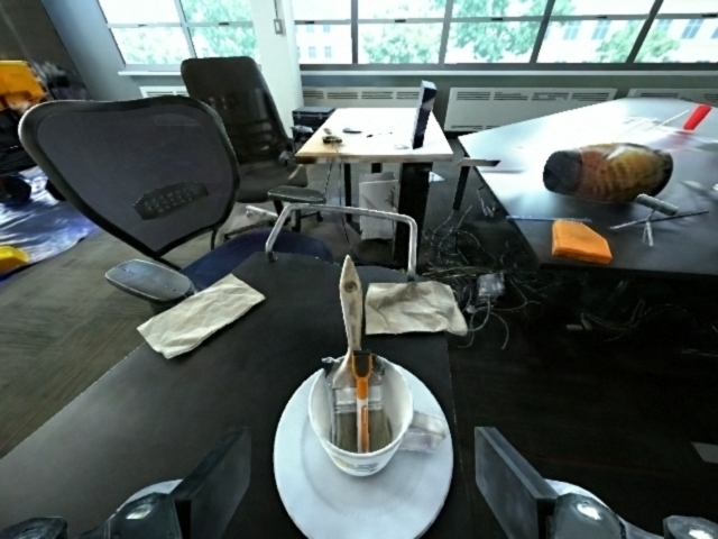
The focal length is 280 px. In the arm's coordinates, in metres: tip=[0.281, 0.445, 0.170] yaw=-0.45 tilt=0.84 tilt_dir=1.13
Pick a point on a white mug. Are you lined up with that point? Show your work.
White mug: pixel (320, 416)
Spot straight below the gripper: (362, 525)
Offset right in the picture ~ -0.041 m
Offset up in the picture ~ 0.073 m
Picture right, in the arm's axes = (cos(yaw), sin(yaw)) = (cos(-0.45), sin(-0.45)) = (0.900, -0.435)
Picture up, in the arm's axes = (-sin(yaw), cos(yaw)) = (0.435, 0.900)
Move = offset right * picture right + offset up * picture up = -0.041 * (0.900, -0.435) + 0.073 * (0.435, 0.900) = (-0.005, 0.084) m
New position = tip + move = (0.281, 0.445) + (-0.005, 0.084) = (0.276, 0.529) m
Length of the move = sqrt((-0.005)**2 + 0.084**2) = 0.084 m
Lined up (within 0.02 m)? 0.084 >= 0.02, so no
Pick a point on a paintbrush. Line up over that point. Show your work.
Paintbrush: pixel (342, 431)
Spot straight below the gripper: (362, 525)
Offset right in the picture ~ -0.020 m
Offset up in the picture ~ 0.066 m
Picture right, in the arm's axes = (cos(yaw), sin(yaw)) = (cos(-0.45), sin(-0.45)) = (0.900, -0.435)
Picture up, in the arm's axes = (-sin(yaw), cos(yaw)) = (0.435, 0.900)
Move = offset right * picture right + offset up * picture up = -0.020 * (0.900, -0.435) + 0.066 * (0.435, 0.900) = (0.011, 0.068) m
New position = tip + move = (0.281, 0.445) + (0.011, 0.068) = (0.292, 0.513) m
Length of the move = sqrt(0.011**2 + 0.068**2) = 0.069 m
Lined up before the move (within 0.02 m)? 0.069 >= 0.02, so no
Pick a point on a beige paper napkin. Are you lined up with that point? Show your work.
Beige paper napkin: pixel (438, 310)
Spot straight below the gripper: (362, 525)
Offset right in the picture ~ 0.125 m
Offset up in the picture ~ 0.257 m
Picture right, in the arm's axes = (cos(yaw), sin(yaw)) = (cos(-0.45), sin(-0.45)) = (0.900, -0.435)
Picture up, in the arm's axes = (-sin(yaw), cos(yaw)) = (0.435, 0.900)
Move = offset right * picture right + offset up * picture up = 0.125 * (0.900, -0.435) + 0.257 * (0.435, 0.900) = (0.224, 0.177) m
New position = tip + move = (0.281, 0.445) + (0.224, 0.177) = (0.505, 0.622) m
Length of the move = sqrt(0.224**2 + 0.177**2) = 0.285 m
Lined up (within 0.02 m)? 0.285 >= 0.02, so no
